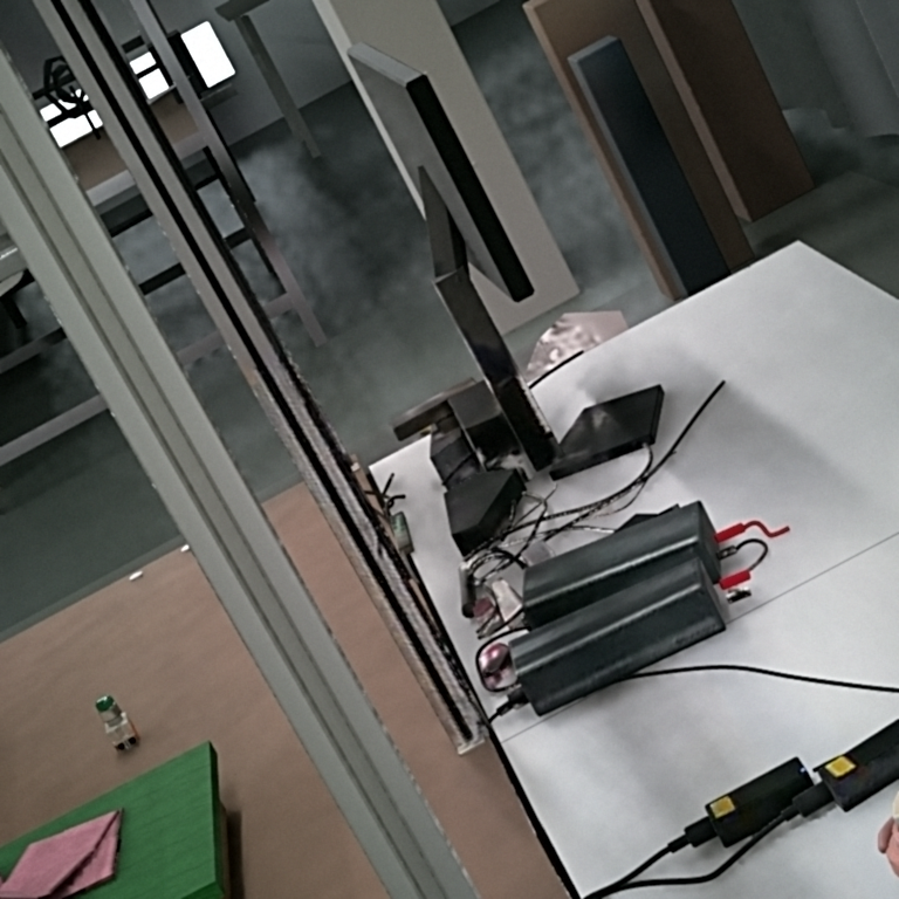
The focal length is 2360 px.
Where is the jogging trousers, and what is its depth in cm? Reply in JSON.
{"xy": [49, 873], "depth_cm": 255.0}
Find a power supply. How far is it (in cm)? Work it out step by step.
Position in the image: (590, 646)
Endpoints: (518, 681), (716, 590)
Apparent size = √((716 - 518)² + (681 - 590)²) = 218 px
True size ≈ 23.4 cm
Distance = focal length · true size / apparent size = 2360 · 23.4 / 218 = 253.3 cm
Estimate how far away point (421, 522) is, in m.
3.297
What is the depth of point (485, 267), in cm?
307.5
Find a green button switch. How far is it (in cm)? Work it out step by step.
Position in the image: (118, 722)
Endpoints: (103, 696), (128, 746)
Apparent size = √((128 - 103)² + (746 - 696)²) = 56 px
True size ≈ 7.4 cm
Distance = focal length · true size / apparent size = 2360 · 7.4 / 56 = 311.9 cm
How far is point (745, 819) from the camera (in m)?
2.129
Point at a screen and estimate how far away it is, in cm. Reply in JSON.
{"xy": [433, 152], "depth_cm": 294.9}
